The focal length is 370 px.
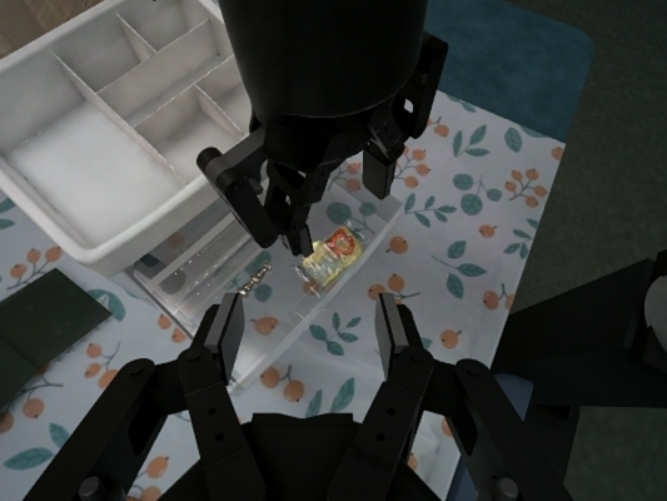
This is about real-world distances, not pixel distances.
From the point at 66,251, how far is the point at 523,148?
59.8 cm

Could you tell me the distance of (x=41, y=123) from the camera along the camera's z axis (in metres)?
0.301

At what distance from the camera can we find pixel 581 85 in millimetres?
638

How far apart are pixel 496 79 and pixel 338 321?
488 mm

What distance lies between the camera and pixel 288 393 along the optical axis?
0.425 metres

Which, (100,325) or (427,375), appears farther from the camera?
(100,325)

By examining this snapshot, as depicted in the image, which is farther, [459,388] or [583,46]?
[583,46]

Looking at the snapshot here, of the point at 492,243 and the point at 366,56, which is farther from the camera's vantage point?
the point at 492,243

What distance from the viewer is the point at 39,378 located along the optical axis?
1.349ft

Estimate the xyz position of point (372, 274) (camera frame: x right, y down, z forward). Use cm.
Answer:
(5.0, 3.2, 48.6)

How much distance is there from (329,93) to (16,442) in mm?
498

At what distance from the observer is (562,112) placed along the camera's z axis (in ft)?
2.012

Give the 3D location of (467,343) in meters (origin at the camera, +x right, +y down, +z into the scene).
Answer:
(0.164, 0.114, 0.462)

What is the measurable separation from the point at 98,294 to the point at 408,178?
0.441m

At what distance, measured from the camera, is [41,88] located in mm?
285

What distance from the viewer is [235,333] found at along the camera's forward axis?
162mm

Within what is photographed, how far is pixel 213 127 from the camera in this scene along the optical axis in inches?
12.49
